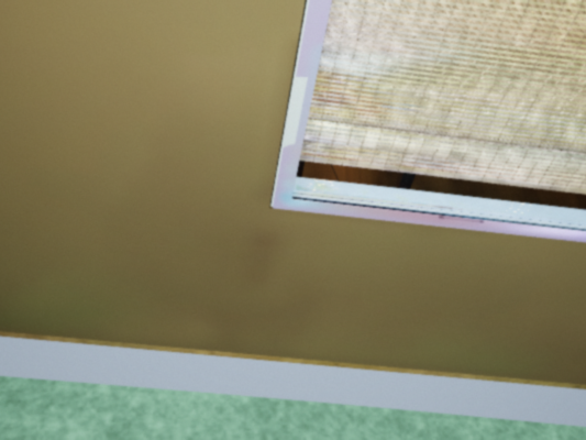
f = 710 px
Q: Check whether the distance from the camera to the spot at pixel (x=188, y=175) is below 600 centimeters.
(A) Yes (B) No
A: A
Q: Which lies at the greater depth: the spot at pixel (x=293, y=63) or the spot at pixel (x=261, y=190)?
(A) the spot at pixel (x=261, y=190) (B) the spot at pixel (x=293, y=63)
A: A
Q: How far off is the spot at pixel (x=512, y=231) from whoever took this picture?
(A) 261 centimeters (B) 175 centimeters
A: A
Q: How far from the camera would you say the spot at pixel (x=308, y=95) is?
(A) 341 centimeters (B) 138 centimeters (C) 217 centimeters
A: C
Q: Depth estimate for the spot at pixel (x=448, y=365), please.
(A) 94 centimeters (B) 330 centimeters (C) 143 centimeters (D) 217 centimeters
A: B
